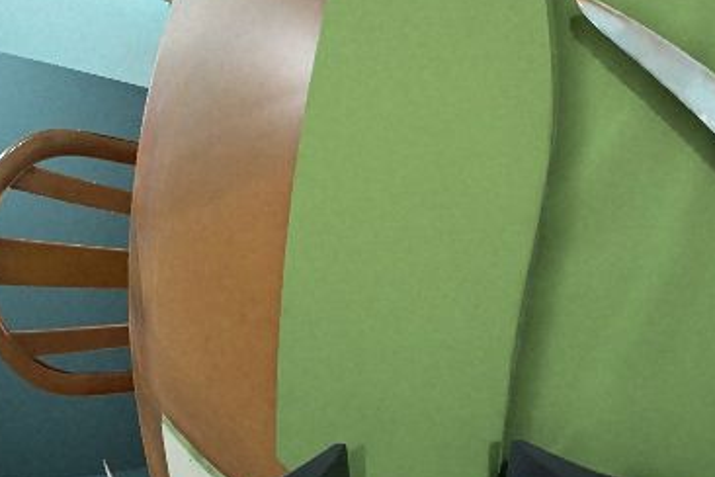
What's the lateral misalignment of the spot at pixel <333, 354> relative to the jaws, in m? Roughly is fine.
It comes to 0.04 m to the left.
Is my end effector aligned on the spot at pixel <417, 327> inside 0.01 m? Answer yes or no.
no
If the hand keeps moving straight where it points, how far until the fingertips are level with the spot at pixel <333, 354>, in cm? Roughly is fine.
7 cm forward.
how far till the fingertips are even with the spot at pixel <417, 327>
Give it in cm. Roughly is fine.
I'd say 4 cm.
